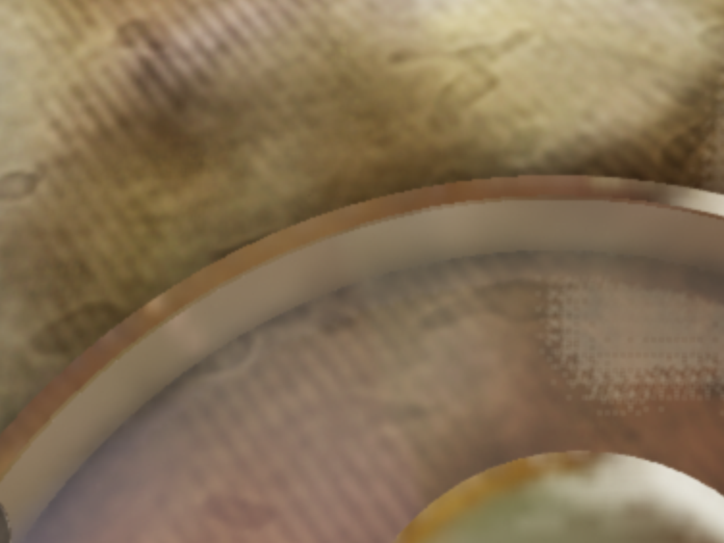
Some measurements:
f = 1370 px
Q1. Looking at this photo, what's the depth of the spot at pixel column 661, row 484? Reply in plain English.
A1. Close to 5.3 inches.

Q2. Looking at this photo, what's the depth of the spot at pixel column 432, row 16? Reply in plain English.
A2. Close to 9.8 inches.

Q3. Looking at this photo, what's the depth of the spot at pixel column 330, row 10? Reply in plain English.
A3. Close to 10.0 inches.

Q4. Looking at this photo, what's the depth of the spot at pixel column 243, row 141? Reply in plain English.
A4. Close to 9.4 inches.

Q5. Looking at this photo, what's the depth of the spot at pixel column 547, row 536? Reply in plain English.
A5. Close to 5.2 inches.

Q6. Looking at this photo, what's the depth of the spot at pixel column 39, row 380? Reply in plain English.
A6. Close to 8.6 inches.

